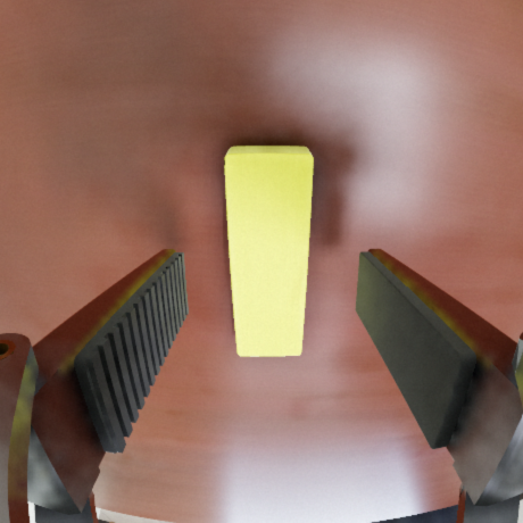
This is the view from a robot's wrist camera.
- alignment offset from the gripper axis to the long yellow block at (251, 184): left: 0.6cm, up: 3.0cm
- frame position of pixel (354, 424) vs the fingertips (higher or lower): lower
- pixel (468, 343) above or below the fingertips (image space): below
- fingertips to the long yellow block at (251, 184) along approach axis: 0.7cm
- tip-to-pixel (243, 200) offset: left: 0.9cm, up: 2.4cm, forward: 0.8cm
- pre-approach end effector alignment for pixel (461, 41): right: 6.9cm, up: 8.6cm
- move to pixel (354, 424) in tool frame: right: 5.3cm, down: 12.4cm, forward: 5.9cm
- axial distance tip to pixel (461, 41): 0.7cm
